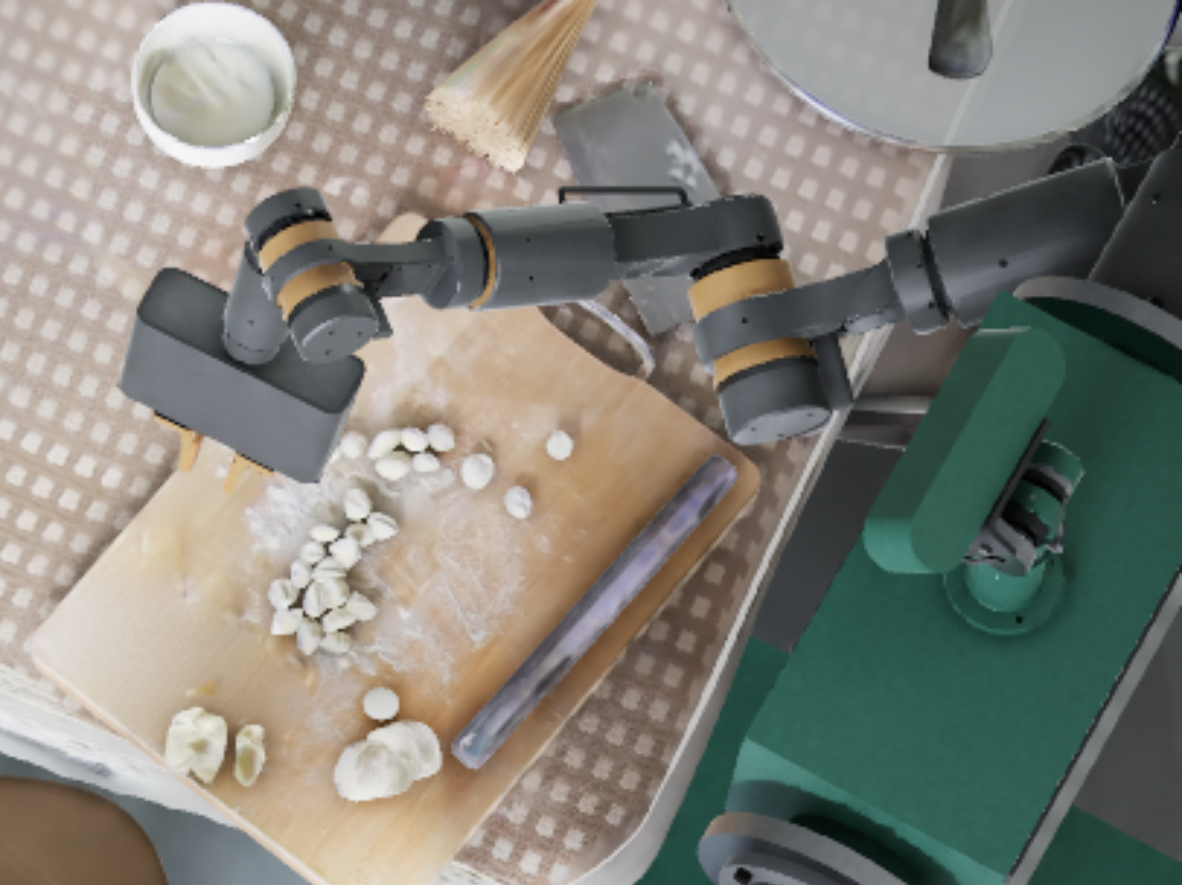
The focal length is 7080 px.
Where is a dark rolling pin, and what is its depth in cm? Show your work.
Position in the image: (708, 481)
Endpoints: (460, 761), (728, 463)
Size in the image = sqrt((728 - 460)^2 + (761 - 463)^2) = 401 px
Actual size ≈ 26.7 cm
Distance = focal length * actual size / size in the image = 7080 * 26.7 / 401 = 471.4 cm
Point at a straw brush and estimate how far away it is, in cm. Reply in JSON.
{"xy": [493, 97], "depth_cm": 462.3}
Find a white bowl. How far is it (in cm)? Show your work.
Position in the image: (246, 80)
Endpoints: (131, 84), (296, 84)
Size in the image = 296 - 131 = 165 px
Actual size ≈ 10.9 cm
Distance = focal length * actual size / size in the image = 7080 * 10.9 / 165 = 467.7 cm
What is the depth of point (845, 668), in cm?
402.7
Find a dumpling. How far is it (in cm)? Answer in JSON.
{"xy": [196, 746], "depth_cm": 449.3}
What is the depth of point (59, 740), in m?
4.54
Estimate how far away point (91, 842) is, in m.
4.82
